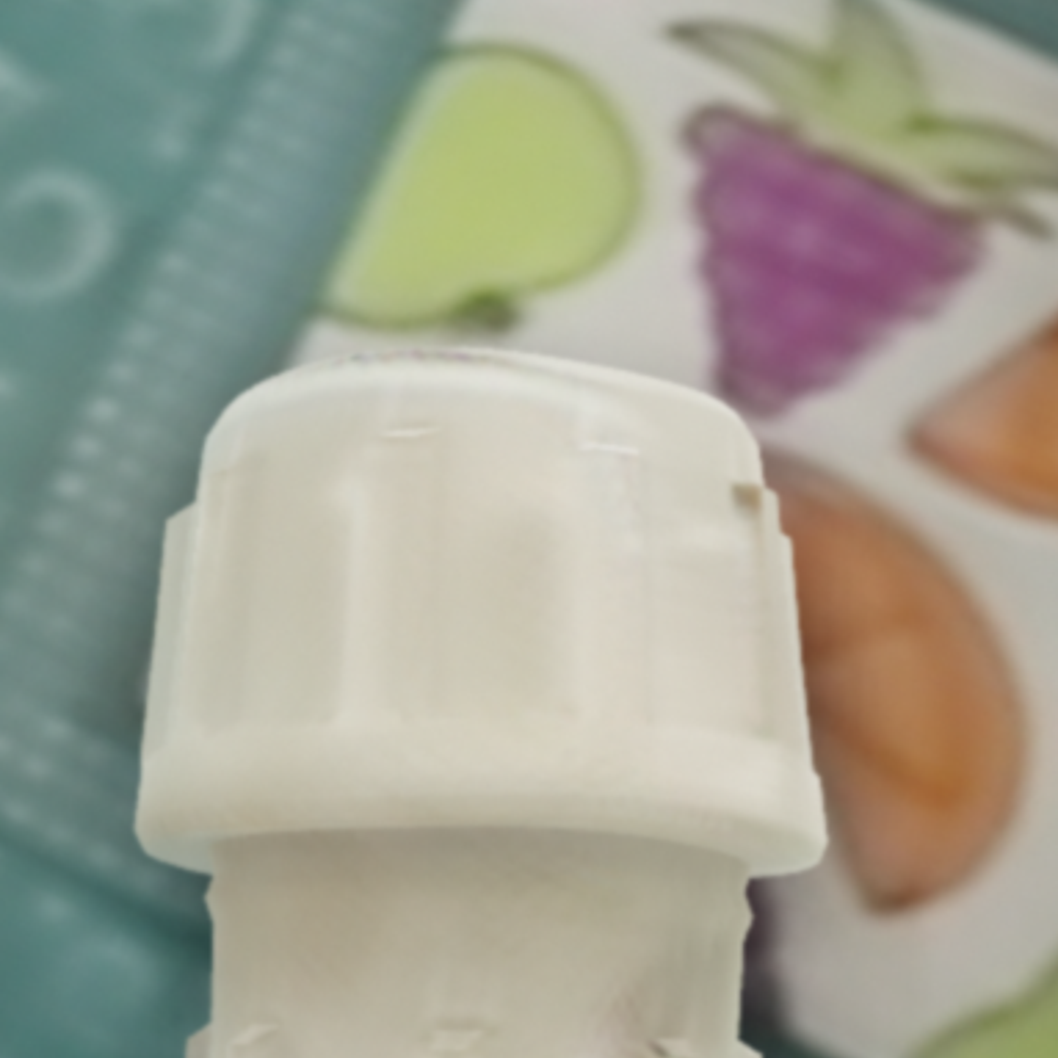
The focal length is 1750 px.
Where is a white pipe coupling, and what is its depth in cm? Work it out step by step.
Position in the image: (506, 584)
Edges: (136, 817), (822, 817)
Size in the image = 822 - 136 = 686 px
Actual size ≈ 3.8 cm
Distance from the camera = focal length × actual size / size in the image = 1750 × 3.8 / 686 = 9.7 cm
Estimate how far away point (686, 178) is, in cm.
14.0
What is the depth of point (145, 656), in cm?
13.1
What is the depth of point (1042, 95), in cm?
14.2
